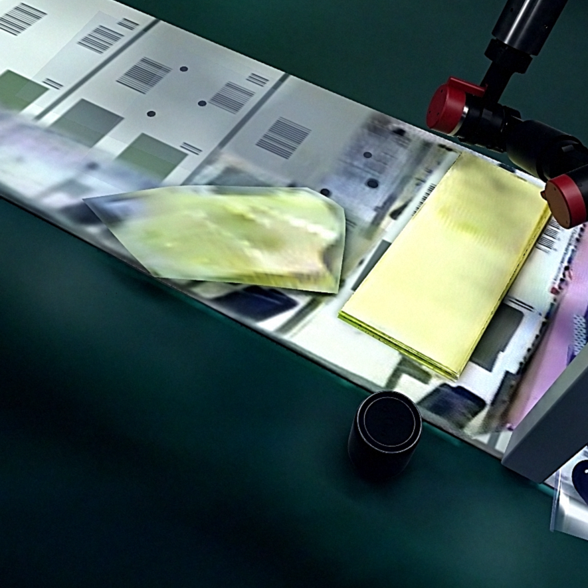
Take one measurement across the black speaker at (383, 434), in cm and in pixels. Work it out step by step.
Physical span ≈ 6.8 cm
Endpoints: (353, 419), (415, 450)
Span in pixels = √((415 − 353)² + (450 − 419)²) = 69 px
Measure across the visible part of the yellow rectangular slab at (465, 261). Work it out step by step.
Physical span ≈ 15.3 cm
Endpoints: (404, 227), (506, 284)
Span in pixels = √((506 − 404)² + (284 − 227)²) = 117 px
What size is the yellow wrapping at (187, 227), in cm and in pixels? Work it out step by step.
Physical span ≈ 30.9 cm
Endpoints: (101, 220), (344, 242)
Span in pixels = √((344 − 101)² + (242 − 220)²) = 244 px
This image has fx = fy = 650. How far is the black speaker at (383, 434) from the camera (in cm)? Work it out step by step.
Depth = focal length × physical span / span in pixels = 650 × 6.8 / 69 = 64.1 cm
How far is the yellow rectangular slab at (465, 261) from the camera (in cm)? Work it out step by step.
Depth = focal length × physical span / span in pixels = 650 × 15.3 / 117 = 85.0 cm
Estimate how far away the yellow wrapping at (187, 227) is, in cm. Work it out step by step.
Depth = focal length × physical span / span in pixels = 650 × 30.9 / 244 = 82.3 cm
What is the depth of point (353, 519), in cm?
67.3
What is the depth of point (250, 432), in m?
0.72
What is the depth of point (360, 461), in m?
0.67
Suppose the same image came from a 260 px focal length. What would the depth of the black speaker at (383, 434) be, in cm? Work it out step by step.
Depth = focal length × physical span / span in pixels = 260 × 6.8 / 69 = 25.6 cm
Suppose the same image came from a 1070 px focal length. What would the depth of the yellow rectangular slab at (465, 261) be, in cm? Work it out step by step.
Depth = focal length × physical span / span in pixels = 1070 × 15.3 / 117 = 139.9 cm
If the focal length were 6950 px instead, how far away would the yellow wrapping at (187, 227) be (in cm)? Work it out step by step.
Depth = focal length × physical span / span in pixels = 6950 × 30.9 / 244 = 880.1 cm
